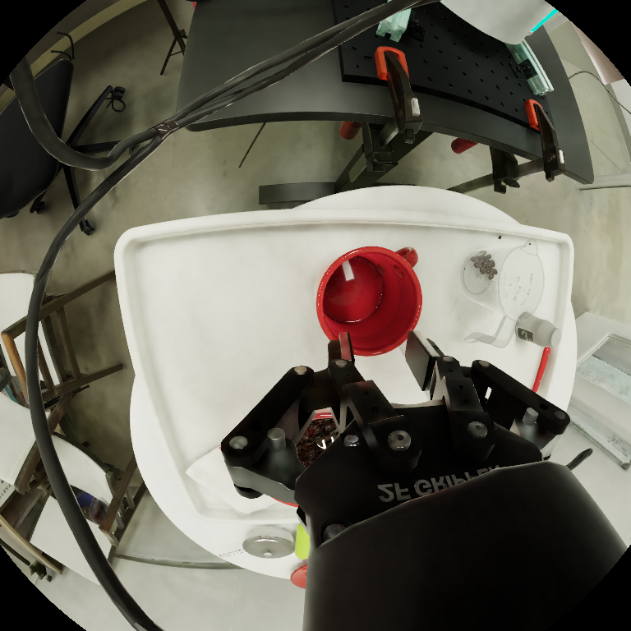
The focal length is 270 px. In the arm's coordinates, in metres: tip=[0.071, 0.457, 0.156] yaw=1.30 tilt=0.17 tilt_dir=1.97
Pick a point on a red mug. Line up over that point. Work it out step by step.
Red mug: at (375, 306)
Spot straight below the gripper: (340, 306)
Gap right in the picture ≈ 0.041 m
Gap up in the picture ≈ -0.001 m
Picture right, in the arm's axes = (cos(yaw), sin(yaw)) = (cos(1.30), sin(1.30)) = (0.267, 0.964)
Picture up, in the arm's axes = (-sin(yaw), cos(yaw)) = (-0.964, 0.267)
Move = gap right × picture right + gap up × picture up = 0.041 × (0.267, 0.964) + (-0.001) × (-0.964, 0.267) = (0.012, 0.039) m
New position = tip + move = (0.071, 0.457) + (0.012, 0.039) = (0.083, 0.496) m
Distance to move = √(0.012² + 0.039²) = 0.041 m
Already lined up (within 0.02 m)? 0.041 ≥ 0.02, so no
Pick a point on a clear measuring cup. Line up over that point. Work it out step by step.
Clear measuring cup: at (491, 273)
Spot straight below the gripper: (340, 306)
Gap right in the picture ≈ 0.144 m
Gap up in the picture ≈ 0.044 m
Picture right, in the arm's axes = (cos(yaw), sin(yaw)) = (cos(1.30), sin(1.30)) = (0.267, 0.964)
Picture up, in the arm's axes = (-sin(yaw), cos(yaw)) = (-0.964, 0.267)
Move = gap right × picture right + gap up × picture up = 0.144 × (0.267, 0.964) + 0.044 × (-0.964, 0.267) = (-0.004, 0.151) m
New position = tip + move = (0.071, 0.457) + (-0.004, 0.151) = (0.067, 0.608) m
Distance to move = √((-0.004)² + 0.151²) = 0.151 m
Already lined up (within 0.02 m)? 0.151 ≥ 0.02, so no
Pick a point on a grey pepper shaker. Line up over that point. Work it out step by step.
Grey pepper shaker: at (532, 329)
Spot straight below the gripper: (340, 306)
Gap right in the picture ≈ 0.278 m
Gap up in the picture ≈ -0.033 m
Picture right, in the arm's axes = (cos(yaw), sin(yaw)) = (cos(1.30), sin(1.30)) = (0.267, 0.964)
Picture up, in the arm's axes = (-sin(yaw), cos(yaw)) = (-0.964, 0.267)
Move = gap right × picture right + gap up × picture up = 0.278 × (0.267, 0.964) + (-0.033) × (-0.964, 0.267) = (0.106, 0.259) m
New position = tip + move = (0.071, 0.457) + (0.106, 0.259) = (0.177, 0.716) m
Distance to move = √(0.106² + 0.259²) = 0.280 m
Already lined up (within 0.02 m)? 0.280 ≥ 0.02, so no
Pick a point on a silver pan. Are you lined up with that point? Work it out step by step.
Silver pan: at (279, 532)
Spot straight below the gripper: (340, 306)
Gap right in the picture ≈ -0.097 m
Gap up in the picture ≈ -0.406 m
Picture right, in the arm's axes = (cos(yaw), sin(yaw)) = (cos(1.30), sin(1.30)) = (0.267, 0.964)
Picture up, in the arm's axes = (-sin(yaw), cos(yaw)) = (-0.964, 0.267)
Move = gap right × picture right + gap up × picture up = -0.097 × (0.267, 0.964) + (-0.406) × (-0.964, 0.267) = (0.365, -0.202) m
New position = tip + move = (0.071, 0.457) + (0.365, -0.202) = (0.436, 0.255) m
Distance to move = √(0.365² + (-0.202)²) = 0.417 m
Lined up (within 0.02 m)? 0.417 ≥ 0.02, so no
